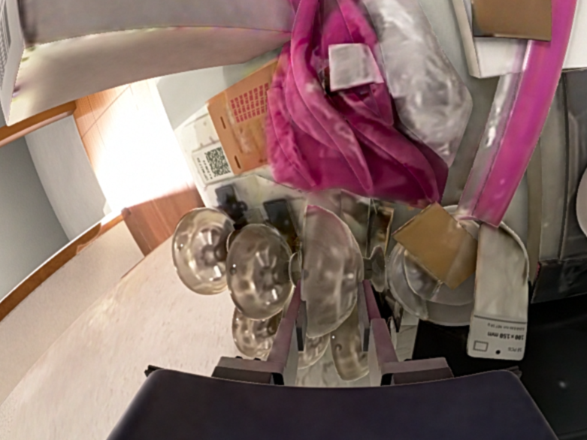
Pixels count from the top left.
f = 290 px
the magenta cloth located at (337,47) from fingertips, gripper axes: Right by 0.003 m; up by 0.160 m; forward by 0.029 m.
